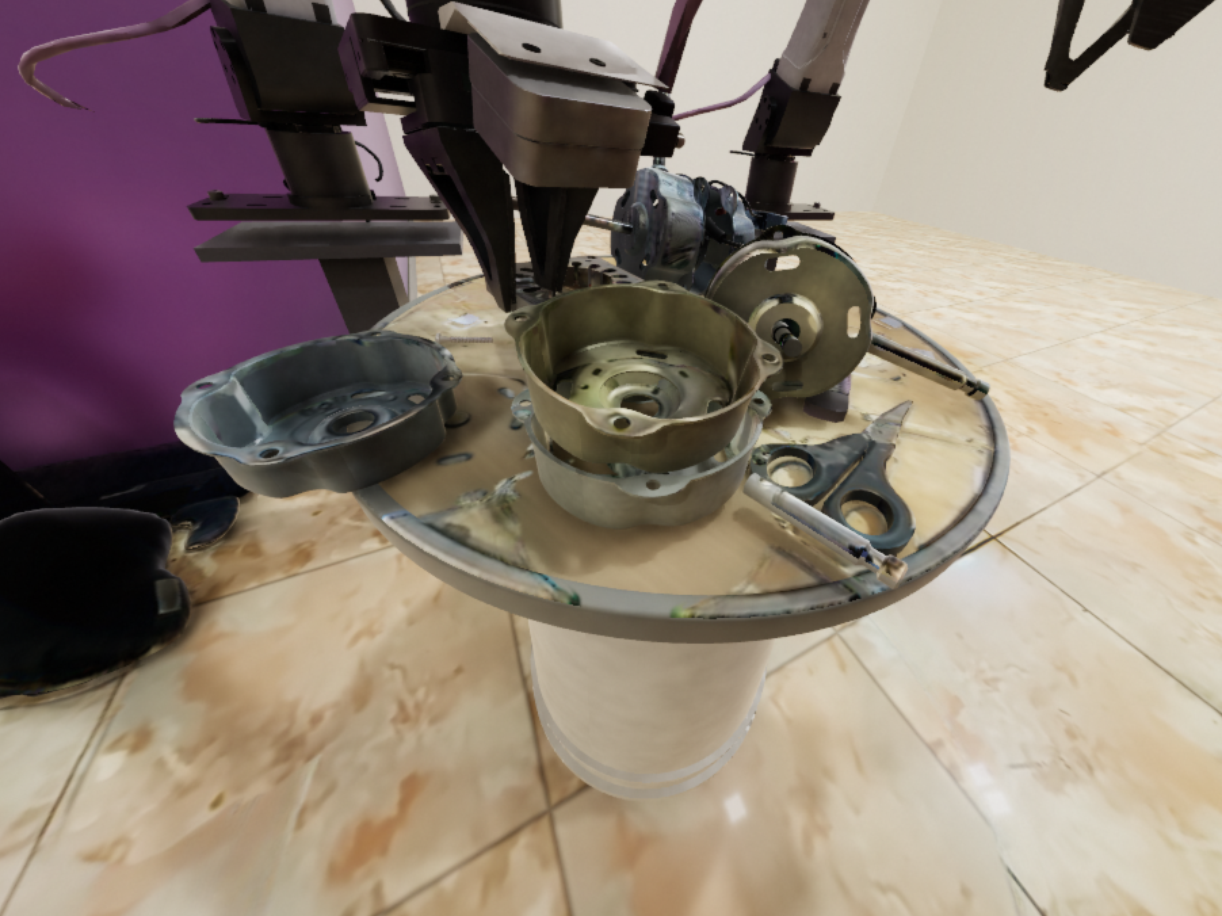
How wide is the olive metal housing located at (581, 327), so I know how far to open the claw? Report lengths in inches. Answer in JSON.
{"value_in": 3.5}
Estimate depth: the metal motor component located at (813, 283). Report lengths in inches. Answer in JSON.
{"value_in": 7.0}
